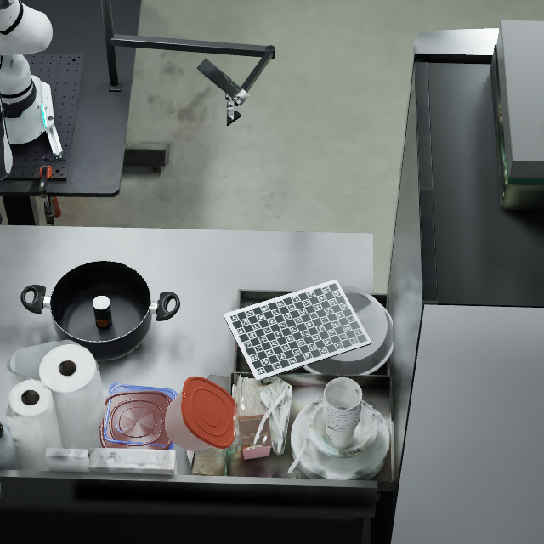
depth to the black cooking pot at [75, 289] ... 3.7 m
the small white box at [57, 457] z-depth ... 3.3 m
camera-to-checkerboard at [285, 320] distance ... 3.6 m
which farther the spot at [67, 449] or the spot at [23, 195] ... the spot at [23, 195]
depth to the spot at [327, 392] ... 3.3 m
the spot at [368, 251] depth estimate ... 3.9 m
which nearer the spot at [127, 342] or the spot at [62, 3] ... the spot at [127, 342]
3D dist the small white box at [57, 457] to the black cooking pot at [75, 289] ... 0.6 m
